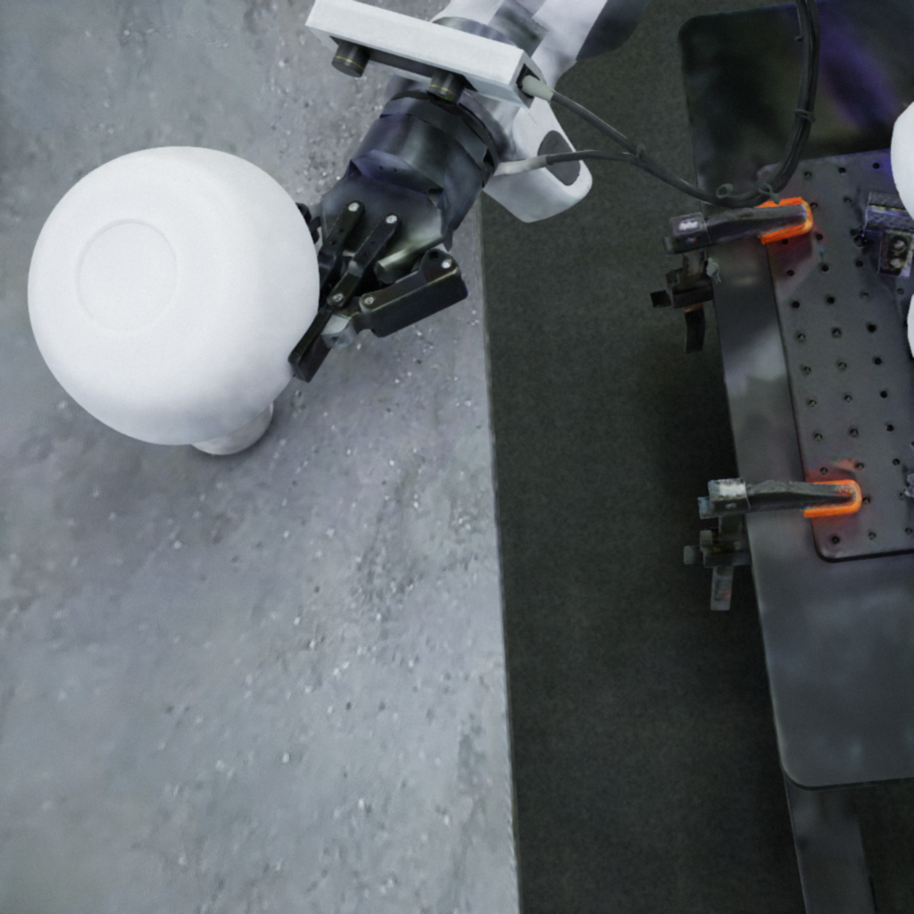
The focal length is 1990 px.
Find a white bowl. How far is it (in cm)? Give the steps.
Location: (130, 320)
Edge pixels: (119, 431), (223, 151)
Size in the image = sqrt((223 - 119)**2 + (431 - 151)**2) = 299 px
Physical size ~ 16.6 cm
Distance from the camera = focal length * physical size / size in the image = 1990 * 16.6 / 299 = 110.5 cm
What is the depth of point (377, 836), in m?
1.22
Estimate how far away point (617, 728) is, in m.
2.22
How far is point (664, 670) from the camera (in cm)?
223.3
